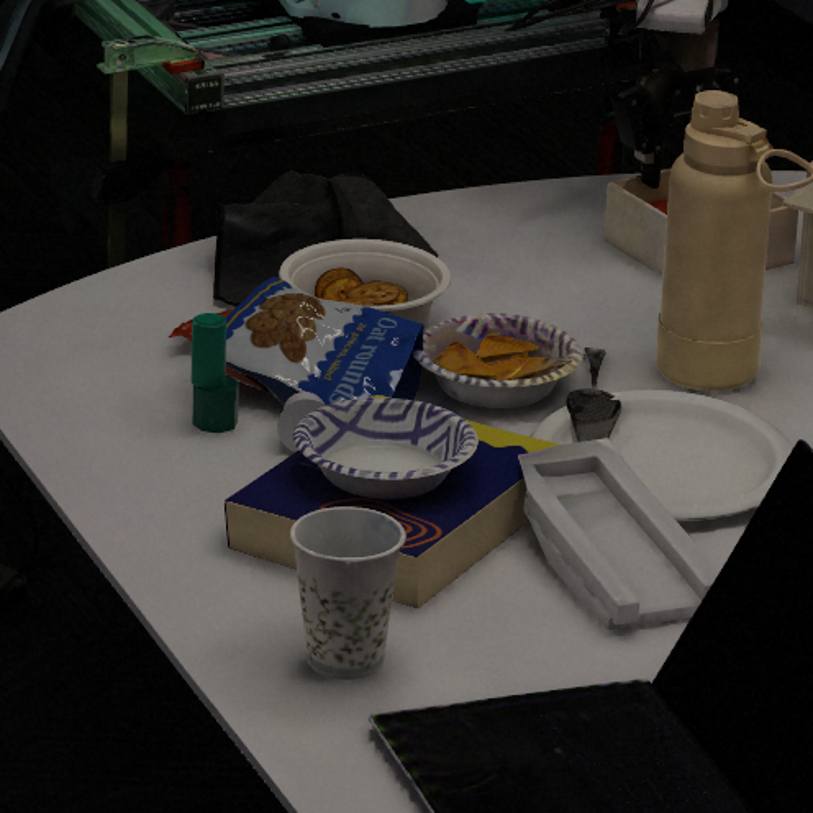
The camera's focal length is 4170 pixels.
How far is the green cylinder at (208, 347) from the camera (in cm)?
361.4
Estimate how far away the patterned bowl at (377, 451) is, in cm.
341.6
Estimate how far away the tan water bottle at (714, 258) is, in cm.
389.0
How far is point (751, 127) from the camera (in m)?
3.648
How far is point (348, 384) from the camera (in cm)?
363.8
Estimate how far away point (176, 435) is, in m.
3.610
